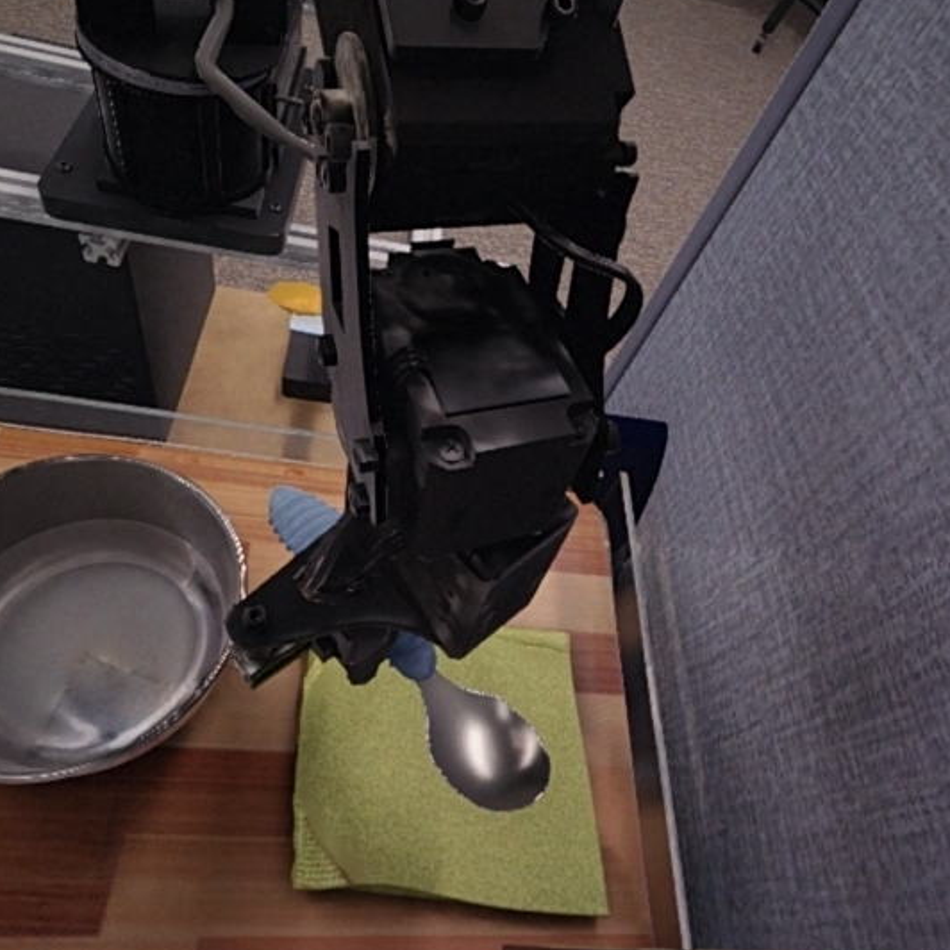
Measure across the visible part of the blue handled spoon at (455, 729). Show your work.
Physical span ≈ 2.7 cm
Edge pixels: (430, 758), (487, 694)
Span in the image = √((487 - 430)² + (758 - 694)²) = 86 px
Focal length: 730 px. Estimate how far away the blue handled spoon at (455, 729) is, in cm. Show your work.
Depth = focal length · physical span / span in the image = 730 · 2.7 / 86 = 22.9 cm
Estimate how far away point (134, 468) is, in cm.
28.6
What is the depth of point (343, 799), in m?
0.268
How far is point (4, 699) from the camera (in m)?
0.266
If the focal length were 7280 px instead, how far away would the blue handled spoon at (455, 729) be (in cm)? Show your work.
Depth = focal length · physical span / span in the image = 7280 · 2.7 / 86 = 228.6 cm
